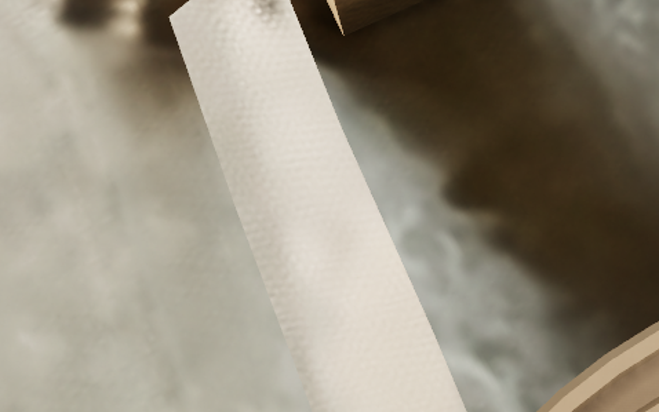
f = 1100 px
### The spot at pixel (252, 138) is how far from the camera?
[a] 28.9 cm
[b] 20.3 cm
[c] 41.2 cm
c

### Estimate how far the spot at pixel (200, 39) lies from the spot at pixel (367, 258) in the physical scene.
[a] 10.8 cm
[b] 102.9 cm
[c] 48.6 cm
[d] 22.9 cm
a

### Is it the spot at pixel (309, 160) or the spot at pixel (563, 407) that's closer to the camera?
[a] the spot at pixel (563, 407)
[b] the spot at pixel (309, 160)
a

